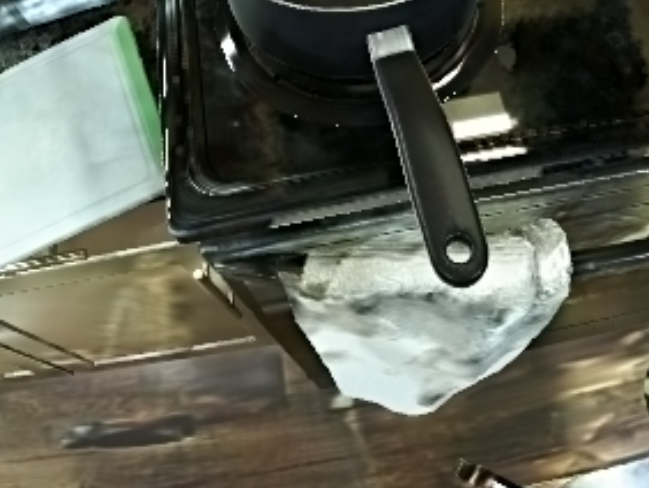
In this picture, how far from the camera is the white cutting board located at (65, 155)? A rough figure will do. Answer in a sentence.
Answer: The camera depth at the white cutting board located at (65, 155) is 60 cm.
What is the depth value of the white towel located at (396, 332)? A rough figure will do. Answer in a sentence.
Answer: In camera coordinates, the white towel located at (396, 332) has a depth of 60 cm.
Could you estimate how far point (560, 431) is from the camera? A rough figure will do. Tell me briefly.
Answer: The camera is separated from point (560, 431) by 128 cm.
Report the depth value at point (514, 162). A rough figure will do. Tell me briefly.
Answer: From the lens, point (514, 162) is about 49 cm away.
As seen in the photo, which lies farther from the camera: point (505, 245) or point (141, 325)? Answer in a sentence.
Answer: Comparing point (505, 245) with point (141, 325), the object at greater depth is point (141, 325).
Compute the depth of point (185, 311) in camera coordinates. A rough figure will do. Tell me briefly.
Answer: The image puts point (185, 311) at a depth of 104 cm.
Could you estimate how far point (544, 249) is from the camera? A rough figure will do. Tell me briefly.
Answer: Along the camera's viewing axis, point (544, 249) is 53 cm out.
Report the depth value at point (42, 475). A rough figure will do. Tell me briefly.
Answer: The distance between the lens and point (42, 475) is 136 cm.
